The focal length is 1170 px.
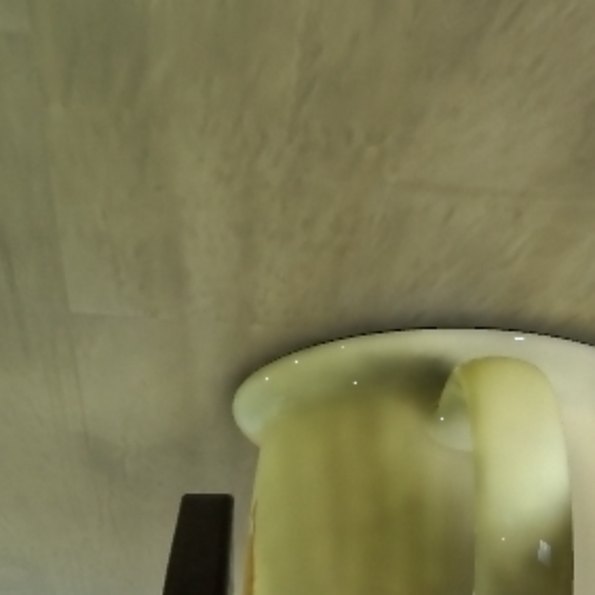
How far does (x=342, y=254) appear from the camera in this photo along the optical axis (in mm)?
205

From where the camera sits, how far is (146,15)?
14.8 centimetres

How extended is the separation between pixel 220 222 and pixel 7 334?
6.8 centimetres

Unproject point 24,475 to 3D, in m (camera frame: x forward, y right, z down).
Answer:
(0.331, -0.077, 0.050)

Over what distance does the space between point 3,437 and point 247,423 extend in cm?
7.4

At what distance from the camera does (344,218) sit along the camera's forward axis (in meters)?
0.193

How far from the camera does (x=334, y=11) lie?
14.6 cm

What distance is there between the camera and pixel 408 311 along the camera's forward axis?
0.225m

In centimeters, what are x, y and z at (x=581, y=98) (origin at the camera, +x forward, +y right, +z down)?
(16.1, 3.9, -2.7)

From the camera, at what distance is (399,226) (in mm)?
195

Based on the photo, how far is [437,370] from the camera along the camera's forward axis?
0.229m

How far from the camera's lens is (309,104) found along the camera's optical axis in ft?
0.538

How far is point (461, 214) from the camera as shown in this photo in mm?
191

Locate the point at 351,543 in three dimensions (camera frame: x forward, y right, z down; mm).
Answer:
(218, 10, 46)

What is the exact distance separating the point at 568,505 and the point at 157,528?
22.1 cm
